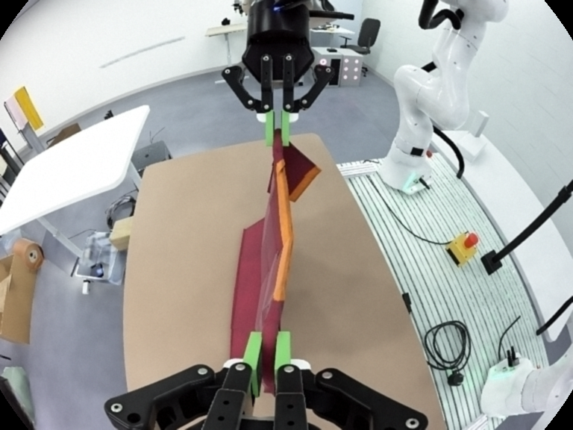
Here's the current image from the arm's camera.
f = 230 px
Q: Which one is closer to the lens, point (171, 331) or point (400, 269), in this image?
A: point (171, 331)
B: point (400, 269)
A: A
Q: Which one is closer to the lens, point (408, 360) or point (103, 395), in this image?
A: point (408, 360)
B: point (103, 395)
A: A
Q: Which one is closer to the lens, point (381, 221) or point (196, 348), in this image?
A: point (381, 221)
B: point (196, 348)
A: B
Q: Camera distance of point (257, 178)?
A: 621 millimetres
B: 414 millimetres
C: 276 millimetres
A: A
Q: Find the real distance, not the image one, between point (196, 348) and point (257, 178).
A: 127 millimetres
B: 445 millimetres
C: 237 millimetres
A: B
